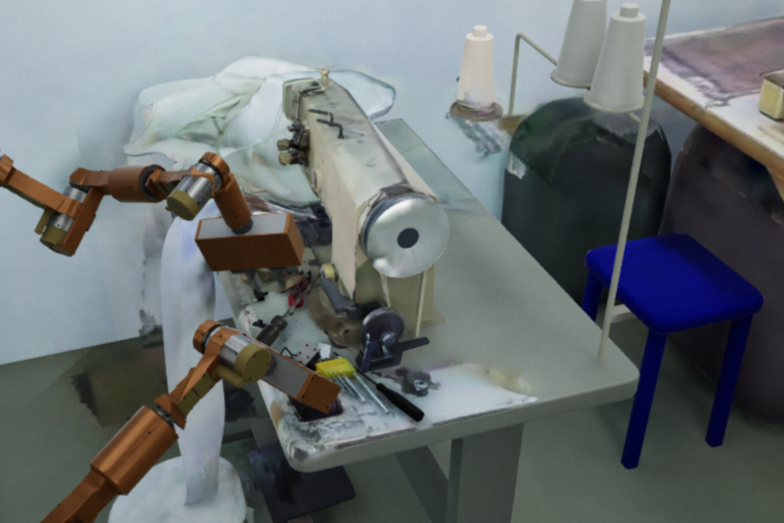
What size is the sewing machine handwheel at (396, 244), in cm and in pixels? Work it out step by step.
Physical span ≈ 13.2 cm
Endpoints: (374, 267), (437, 204)
Apparent span = √((437 − 374)² + (267 − 204)²) = 89 px
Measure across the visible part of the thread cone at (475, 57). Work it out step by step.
Physical span ≈ 13.6 cm
Endpoints: (475, 26), (475, 109)
Apparent span = 109 − 26 = 83 px
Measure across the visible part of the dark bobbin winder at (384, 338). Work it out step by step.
Physical span ≈ 10.0 cm
Endpoints: (355, 359), (406, 323)
Apparent span = √((406 − 355)² + (359 − 323)²) = 62 px
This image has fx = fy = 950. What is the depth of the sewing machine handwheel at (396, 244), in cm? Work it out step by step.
Depth = focal length × physical span ÷ apparent span = 950 × 13.2 ÷ 89 = 140.9 cm
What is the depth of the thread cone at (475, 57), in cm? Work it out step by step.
Depth = focal length × physical span ÷ apparent span = 950 × 13.6 ÷ 83 = 155.7 cm
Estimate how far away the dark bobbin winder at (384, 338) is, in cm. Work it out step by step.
Depth = focal length × physical span ÷ apparent span = 950 × 10.0 ÷ 62 = 153.2 cm
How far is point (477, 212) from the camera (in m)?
1.898
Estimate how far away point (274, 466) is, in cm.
237.4
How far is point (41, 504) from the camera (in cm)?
240.5
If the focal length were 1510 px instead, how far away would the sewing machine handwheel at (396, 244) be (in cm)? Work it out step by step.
Depth = focal length × physical span ÷ apparent span = 1510 × 13.2 ÷ 89 = 224.0 cm
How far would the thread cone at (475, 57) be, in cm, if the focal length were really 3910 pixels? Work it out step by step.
Depth = focal length × physical span ÷ apparent span = 3910 × 13.6 ÷ 83 = 640.7 cm
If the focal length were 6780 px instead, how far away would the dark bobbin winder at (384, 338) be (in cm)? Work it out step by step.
Depth = focal length × physical span ÷ apparent span = 6780 × 10.0 ÷ 62 = 1093.5 cm
